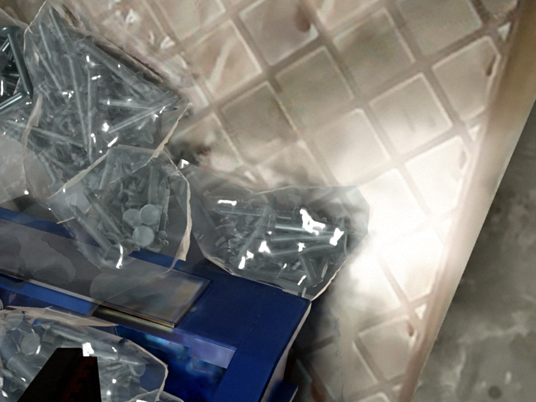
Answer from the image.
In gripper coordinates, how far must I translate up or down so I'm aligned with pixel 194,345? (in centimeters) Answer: Down 3.6 cm.
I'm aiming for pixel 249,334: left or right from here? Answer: Left.
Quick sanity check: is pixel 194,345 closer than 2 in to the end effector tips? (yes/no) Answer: No.
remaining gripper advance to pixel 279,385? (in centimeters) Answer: 12.5 cm.
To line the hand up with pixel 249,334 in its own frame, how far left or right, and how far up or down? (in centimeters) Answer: Left 2.6 cm, down 3.6 cm.
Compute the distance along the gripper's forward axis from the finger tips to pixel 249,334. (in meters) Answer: 0.072 m.
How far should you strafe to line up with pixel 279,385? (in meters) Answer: Left 0.021 m.
